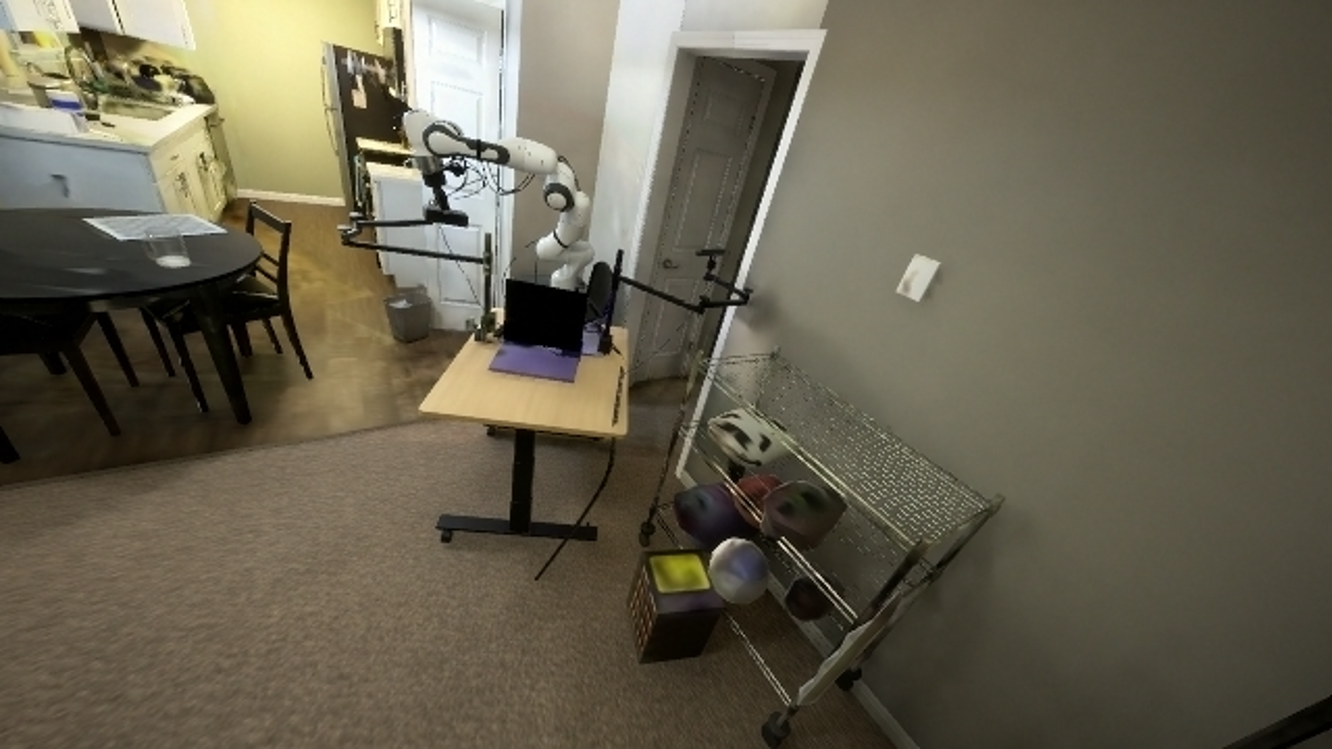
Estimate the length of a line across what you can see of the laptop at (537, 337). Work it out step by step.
Physical size ~ 38.1 cm
Edges: (531, 376), (547, 285)
Size in the image = sqrt((547 - 531)**2 + (376 - 285)**2) = 92 px
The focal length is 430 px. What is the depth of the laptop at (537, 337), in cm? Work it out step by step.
Distance from the camera = focal length * physical size / size in the image = 430 * 38.1 / 92 = 178.1 cm
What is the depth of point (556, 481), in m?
2.23
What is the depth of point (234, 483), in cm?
182.3
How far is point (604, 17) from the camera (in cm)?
239.1
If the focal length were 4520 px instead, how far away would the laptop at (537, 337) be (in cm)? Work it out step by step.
Distance from the camera = focal length * physical size / size in the image = 4520 * 38.1 / 92 = 1871.9 cm
